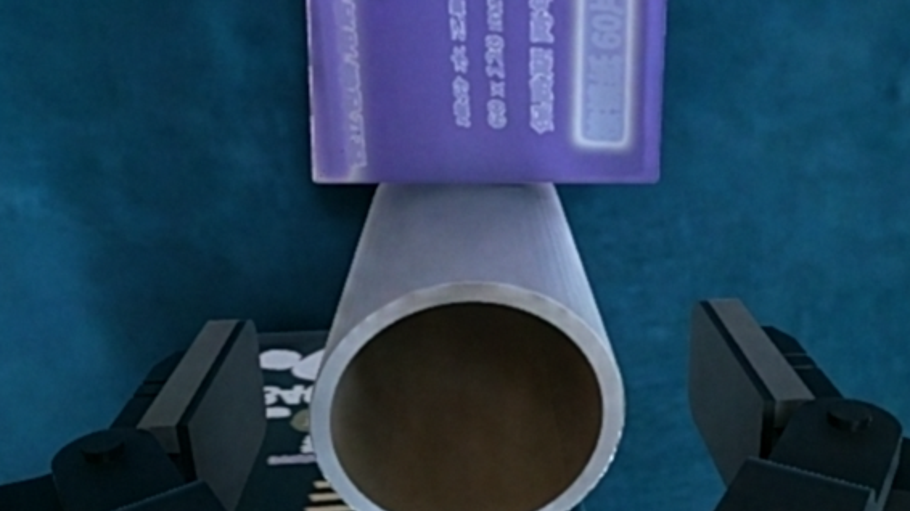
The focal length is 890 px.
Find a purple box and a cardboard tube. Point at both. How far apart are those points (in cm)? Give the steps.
Purple box: at (425, 44), depth ≈ 16.2 cm
Cardboard tube: at (457, 428), depth ≈ 16.9 cm
Gap in the image plane ≈ 7.1 cm
Depth gap = 16.9 − 16.2 = 0.7 cm
Total distance = √(gap in the image plane² + depth gap²) = √(7.1² + 0.7²) = 7.1 cm
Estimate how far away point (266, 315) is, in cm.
23.1
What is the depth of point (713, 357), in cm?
13.8
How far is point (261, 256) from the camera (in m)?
0.225
